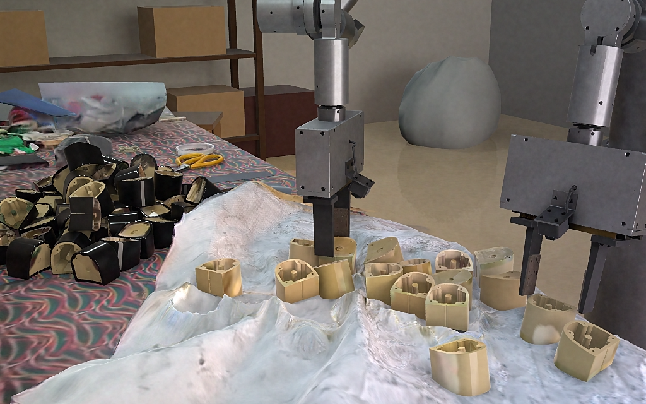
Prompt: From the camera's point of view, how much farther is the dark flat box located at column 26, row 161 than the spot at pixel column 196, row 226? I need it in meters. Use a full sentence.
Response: Compared with the spot at pixel column 196, row 226, the dark flat box located at column 26, row 161 is farther from the lens by 0.59 metres.

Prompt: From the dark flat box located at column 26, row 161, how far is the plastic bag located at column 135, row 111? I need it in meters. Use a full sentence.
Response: The actual distance between the dark flat box located at column 26, row 161 and the plastic bag located at column 135, row 111 is close to 0.36 metres.

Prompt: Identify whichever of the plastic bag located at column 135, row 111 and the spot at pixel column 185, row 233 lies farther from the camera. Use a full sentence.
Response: In terms of distance to the camera, between the plastic bag located at column 135, row 111 and the spot at pixel column 185, row 233 the larger belongs to the plastic bag located at column 135, row 111.

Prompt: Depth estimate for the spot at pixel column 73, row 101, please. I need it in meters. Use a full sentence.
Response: The spot at pixel column 73, row 101 has a depth from the camera of 1.87 metres.

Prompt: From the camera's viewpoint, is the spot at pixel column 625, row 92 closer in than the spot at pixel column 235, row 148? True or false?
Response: true

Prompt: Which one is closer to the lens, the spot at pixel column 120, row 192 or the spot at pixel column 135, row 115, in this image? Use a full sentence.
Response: From the camera's viewpoint, the closer of the spot at pixel column 120, row 192 and the spot at pixel column 135, row 115 is the spot at pixel column 120, row 192.

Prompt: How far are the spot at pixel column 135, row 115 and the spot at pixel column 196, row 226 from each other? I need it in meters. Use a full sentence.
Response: The segment joining the spot at pixel column 135, row 115 and the spot at pixel column 196, row 226 has a length of 0.97 metres.

